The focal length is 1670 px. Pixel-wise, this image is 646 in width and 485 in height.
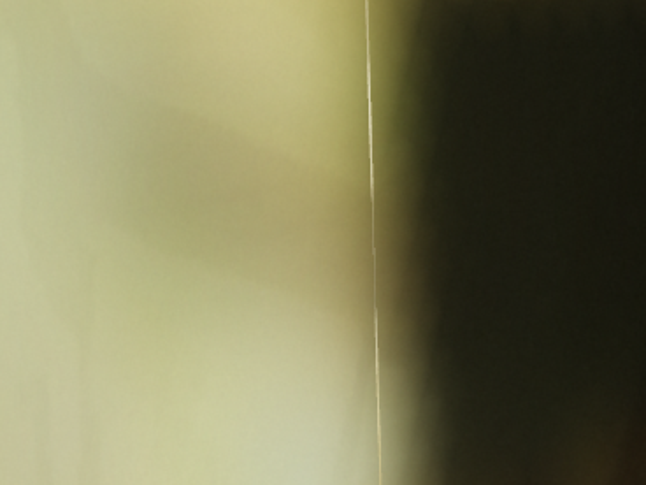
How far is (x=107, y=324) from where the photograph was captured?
56.0cm

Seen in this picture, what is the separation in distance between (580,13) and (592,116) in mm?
52

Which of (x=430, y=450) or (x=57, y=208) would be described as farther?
(x=430, y=450)

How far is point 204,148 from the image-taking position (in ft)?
1.94

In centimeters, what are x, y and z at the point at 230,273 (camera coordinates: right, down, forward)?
(-3.3, 1.1, 60.8)

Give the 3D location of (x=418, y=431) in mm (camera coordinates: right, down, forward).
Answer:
(41, 81, 711)

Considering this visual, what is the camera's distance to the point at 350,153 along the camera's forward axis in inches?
25.99

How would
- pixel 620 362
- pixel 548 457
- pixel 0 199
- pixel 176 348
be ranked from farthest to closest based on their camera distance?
pixel 620 362
pixel 548 457
pixel 176 348
pixel 0 199

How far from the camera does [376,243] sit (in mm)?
678

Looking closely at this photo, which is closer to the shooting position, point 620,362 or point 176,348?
point 176,348

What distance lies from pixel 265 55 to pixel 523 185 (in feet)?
0.64

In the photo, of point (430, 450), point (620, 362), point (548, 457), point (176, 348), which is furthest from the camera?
point (620, 362)

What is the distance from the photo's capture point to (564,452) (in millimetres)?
815

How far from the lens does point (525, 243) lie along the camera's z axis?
0.77 m

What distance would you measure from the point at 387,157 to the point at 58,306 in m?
0.19

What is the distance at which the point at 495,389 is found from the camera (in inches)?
29.91

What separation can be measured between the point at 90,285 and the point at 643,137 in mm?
398

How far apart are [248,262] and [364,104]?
0.300 ft

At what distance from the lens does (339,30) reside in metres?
0.65

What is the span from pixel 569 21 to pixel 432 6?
117 millimetres

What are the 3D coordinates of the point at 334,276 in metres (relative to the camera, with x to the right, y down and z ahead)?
(0.005, 0.013, 0.657)

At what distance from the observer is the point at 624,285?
0.85m
